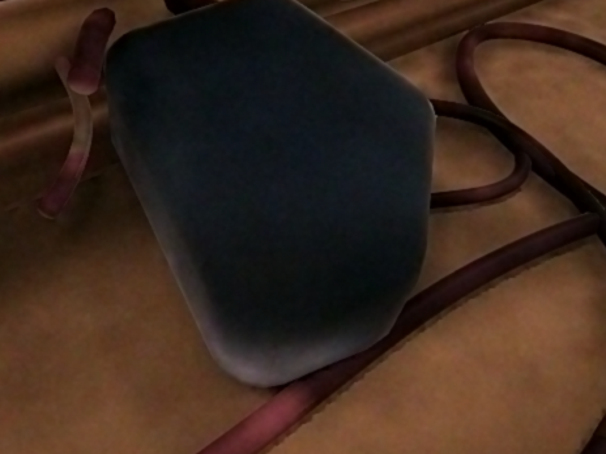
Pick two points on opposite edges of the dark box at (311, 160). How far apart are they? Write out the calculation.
True size ≈ 14.4 cm
Opposite edges: (154, 233), (432, 105)
Apparent size = √((432 - 154)² + (233 - 105)²) = 306 px
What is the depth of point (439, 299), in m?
0.261
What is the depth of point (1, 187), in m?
0.299
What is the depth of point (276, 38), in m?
0.283
